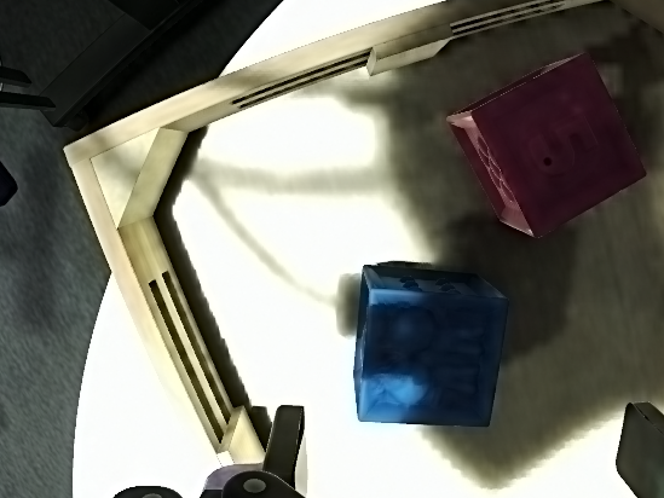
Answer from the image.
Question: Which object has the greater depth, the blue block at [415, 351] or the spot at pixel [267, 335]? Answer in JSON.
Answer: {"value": "spot at pixel [267, 335]"}

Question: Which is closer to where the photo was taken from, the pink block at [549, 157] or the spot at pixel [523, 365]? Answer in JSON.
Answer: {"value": "pink block at [549, 157]"}

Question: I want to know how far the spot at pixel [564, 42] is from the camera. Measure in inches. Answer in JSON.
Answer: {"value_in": 10.4}

